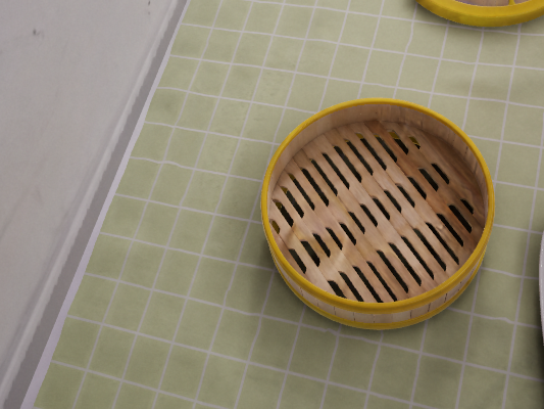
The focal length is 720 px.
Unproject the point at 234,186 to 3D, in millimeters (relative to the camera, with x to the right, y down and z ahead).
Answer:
(-41, -19, 772)

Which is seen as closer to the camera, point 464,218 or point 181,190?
point 464,218

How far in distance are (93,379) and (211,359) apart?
119 millimetres

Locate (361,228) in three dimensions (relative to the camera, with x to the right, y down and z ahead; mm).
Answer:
(91, 24, 733)

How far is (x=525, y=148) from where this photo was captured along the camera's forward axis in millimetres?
745

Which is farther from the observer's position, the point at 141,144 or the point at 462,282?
the point at 141,144

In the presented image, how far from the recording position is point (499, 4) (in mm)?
803

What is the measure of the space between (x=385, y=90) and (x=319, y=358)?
0.306 meters

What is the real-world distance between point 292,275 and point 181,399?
16.4cm

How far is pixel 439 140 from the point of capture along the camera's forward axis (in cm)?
73.2

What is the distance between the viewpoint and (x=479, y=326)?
675 mm

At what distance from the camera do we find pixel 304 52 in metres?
0.831

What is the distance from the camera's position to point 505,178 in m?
0.734

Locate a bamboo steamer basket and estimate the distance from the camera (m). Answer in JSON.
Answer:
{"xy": [471, 185], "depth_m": 0.707}

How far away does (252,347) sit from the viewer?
0.696m

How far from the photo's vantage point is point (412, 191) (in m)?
0.712

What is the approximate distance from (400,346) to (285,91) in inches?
12.34

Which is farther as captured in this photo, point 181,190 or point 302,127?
point 181,190
